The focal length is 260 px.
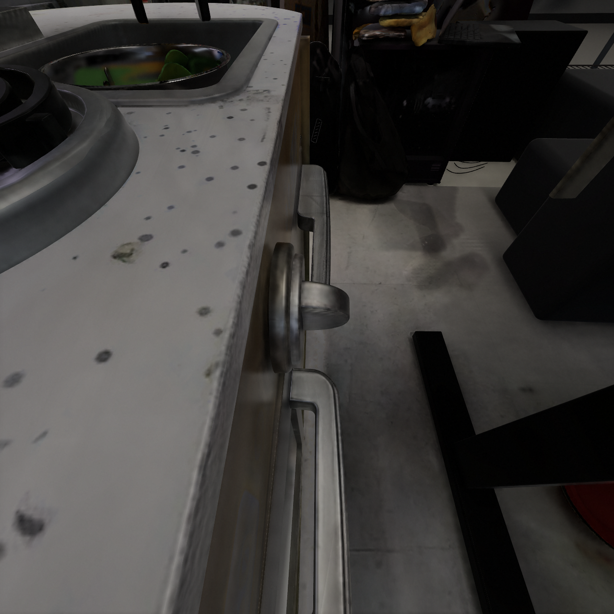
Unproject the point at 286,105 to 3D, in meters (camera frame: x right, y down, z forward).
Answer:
(-0.011, -0.109, 0.140)

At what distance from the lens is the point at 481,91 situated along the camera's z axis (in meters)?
1.039

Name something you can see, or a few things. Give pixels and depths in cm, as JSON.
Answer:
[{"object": "black bag", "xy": [378, 139], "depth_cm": 86.2}, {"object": "laptop", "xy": [490, 35], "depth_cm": 79.6}, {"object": "oven knob", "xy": [306, 315], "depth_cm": 10.7}]

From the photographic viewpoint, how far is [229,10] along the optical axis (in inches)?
12.51

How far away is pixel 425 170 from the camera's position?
107.8 centimetres

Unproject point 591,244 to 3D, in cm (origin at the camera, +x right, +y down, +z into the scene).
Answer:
(62.6, -13.7, 57.2)

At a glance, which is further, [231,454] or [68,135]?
[68,135]

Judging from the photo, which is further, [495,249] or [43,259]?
[495,249]

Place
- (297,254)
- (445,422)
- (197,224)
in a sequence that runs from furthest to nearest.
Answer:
(445,422) > (297,254) > (197,224)

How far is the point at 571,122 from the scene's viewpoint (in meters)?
0.969

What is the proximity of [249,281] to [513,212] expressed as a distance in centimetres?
119.2

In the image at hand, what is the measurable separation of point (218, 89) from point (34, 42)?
0.207m

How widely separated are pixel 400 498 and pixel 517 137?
1.508 m

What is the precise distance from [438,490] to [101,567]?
2.062 ft

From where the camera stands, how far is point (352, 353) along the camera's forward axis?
2.188 feet

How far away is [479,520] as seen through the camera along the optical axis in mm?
442

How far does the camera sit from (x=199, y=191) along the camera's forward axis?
80 mm

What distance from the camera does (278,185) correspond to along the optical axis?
0.439ft
